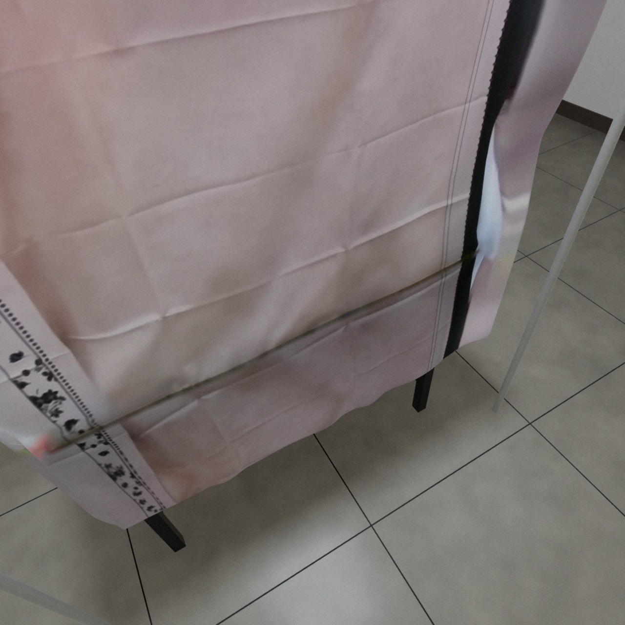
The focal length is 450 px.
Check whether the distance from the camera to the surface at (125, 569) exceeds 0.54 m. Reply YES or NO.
YES
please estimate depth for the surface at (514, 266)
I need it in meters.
Looks like 2.08 m.
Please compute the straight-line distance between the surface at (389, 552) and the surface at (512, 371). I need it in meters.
Estimated: 0.65 m.
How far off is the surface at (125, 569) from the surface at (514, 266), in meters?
About 1.91 m, straight-line.
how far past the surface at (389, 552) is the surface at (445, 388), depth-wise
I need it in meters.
It's 0.36 m deeper.
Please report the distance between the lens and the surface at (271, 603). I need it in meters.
The surface at (271, 603) sits about 1.24 m away.
